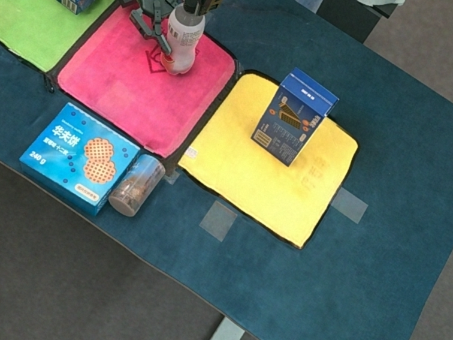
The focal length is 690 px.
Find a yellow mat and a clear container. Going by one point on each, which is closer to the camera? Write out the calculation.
Yellow mat: pixel (230, 124), depth: about 141.7 cm
Clear container: pixel (149, 175), depth: about 128.0 cm
Depths: 128.0 < 141.7
Answer: clear container
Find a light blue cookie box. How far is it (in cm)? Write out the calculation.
Location: (86, 176)
Opposite edges: (56, 192), (101, 123)
Apparent size = sqrt((101 - 56)^2 + (192 - 123)^2) = 82 px
Physical size: about 15.5 cm
Depth = focal length * physical size / apparent size = 690 * 15.5 / 82 = 130.4 cm
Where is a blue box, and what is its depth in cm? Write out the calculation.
Location: (305, 104)
Opposite edges: (270, 101), (314, 133)
Apparent size = sqrt((314 - 270)^2 + (133 - 101)^2) = 54 px
Physical size: about 9.9 cm
Depth = focal length * physical size / apparent size = 690 * 9.9 / 54 = 126.5 cm
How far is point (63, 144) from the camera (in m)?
1.27
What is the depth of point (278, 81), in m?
1.48
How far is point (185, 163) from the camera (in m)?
1.36
